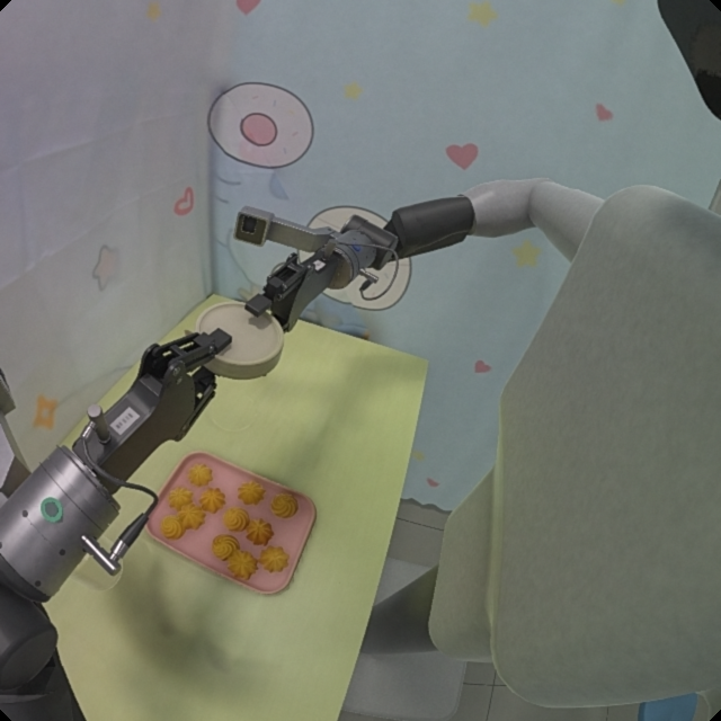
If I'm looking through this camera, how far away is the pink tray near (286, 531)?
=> Close to 0.460 meters.
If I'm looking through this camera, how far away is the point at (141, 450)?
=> Close to 0.191 meters.
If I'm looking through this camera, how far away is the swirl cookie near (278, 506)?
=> Close to 0.475 meters.
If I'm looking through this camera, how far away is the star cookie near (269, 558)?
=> Close to 0.412 meters.
